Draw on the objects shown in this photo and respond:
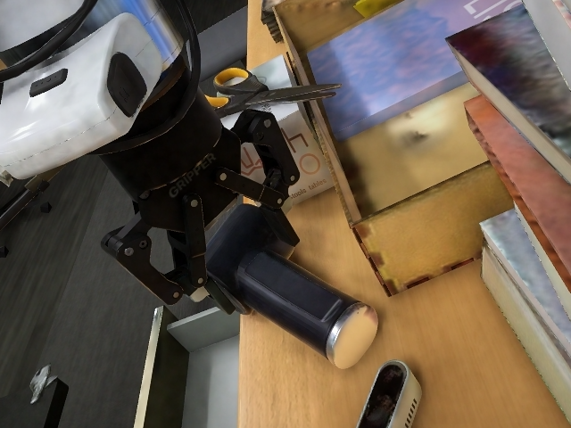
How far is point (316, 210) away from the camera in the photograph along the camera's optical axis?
0.514m

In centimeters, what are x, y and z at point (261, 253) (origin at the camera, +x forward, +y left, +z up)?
(42.2, 1.8, -3.1)

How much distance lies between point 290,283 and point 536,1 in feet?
0.799

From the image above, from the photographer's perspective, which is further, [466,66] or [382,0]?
[382,0]

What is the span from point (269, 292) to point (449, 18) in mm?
411

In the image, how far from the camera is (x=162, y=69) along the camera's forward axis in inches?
11.11

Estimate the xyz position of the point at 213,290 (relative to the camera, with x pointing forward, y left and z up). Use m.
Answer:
(0.377, 0.050, -0.053)

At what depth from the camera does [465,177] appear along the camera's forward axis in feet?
1.127

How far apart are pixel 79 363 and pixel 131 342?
241 mm

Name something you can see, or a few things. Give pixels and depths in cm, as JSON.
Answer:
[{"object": "scissors", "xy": [244, 93], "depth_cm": 53.6}, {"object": "blue-grey book", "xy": [516, 245], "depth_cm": 31.3}]

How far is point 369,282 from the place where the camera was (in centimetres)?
42.0

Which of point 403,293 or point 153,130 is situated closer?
point 153,130

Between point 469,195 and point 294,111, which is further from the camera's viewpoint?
point 294,111

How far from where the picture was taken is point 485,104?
26.5 cm

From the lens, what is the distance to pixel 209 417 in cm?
71.2

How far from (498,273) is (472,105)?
125 mm

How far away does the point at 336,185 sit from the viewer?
1.291 ft

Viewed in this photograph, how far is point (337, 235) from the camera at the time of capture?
475 millimetres
